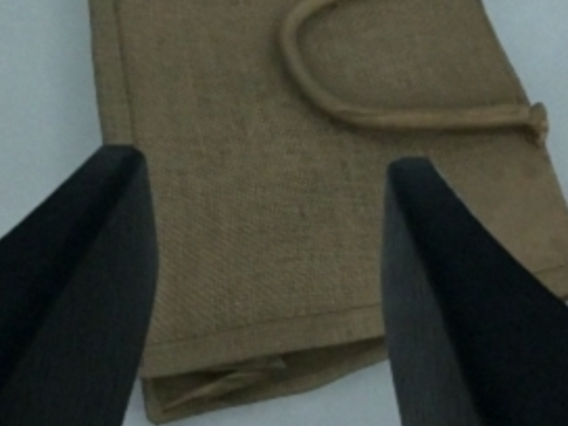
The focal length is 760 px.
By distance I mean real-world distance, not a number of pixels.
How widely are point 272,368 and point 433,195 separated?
0.34 metres

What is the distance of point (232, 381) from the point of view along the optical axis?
43.0 cm

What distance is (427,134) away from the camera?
46.5 cm

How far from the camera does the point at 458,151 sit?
1.513ft

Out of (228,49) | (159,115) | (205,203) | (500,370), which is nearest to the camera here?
(500,370)

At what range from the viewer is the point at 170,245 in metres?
0.42

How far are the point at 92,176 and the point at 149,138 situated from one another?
374 millimetres

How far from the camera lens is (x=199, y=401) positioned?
0.44 m

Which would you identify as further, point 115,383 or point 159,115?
point 159,115

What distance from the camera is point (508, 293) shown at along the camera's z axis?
0.232ft

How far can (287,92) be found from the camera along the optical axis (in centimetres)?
47.9

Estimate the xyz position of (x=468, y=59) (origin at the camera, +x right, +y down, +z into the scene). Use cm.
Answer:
(12.0, -10.0, 48.0)

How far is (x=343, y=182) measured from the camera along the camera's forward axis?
0.45m

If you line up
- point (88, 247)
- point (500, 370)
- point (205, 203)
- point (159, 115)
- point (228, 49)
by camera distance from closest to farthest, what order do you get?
point (500, 370) → point (88, 247) → point (205, 203) → point (159, 115) → point (228, 49)

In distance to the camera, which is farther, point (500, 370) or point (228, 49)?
point (228, 49)

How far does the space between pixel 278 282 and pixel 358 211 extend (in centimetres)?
6.3

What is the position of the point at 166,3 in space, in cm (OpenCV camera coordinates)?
(-8.2, -14.7, 51.7)

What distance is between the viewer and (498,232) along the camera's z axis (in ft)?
1.47

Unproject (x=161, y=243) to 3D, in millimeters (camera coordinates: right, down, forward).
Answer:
(-66, 15, 424)

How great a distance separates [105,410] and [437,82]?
417mm

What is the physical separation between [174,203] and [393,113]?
0.457ft

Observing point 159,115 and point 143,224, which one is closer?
point 143,224
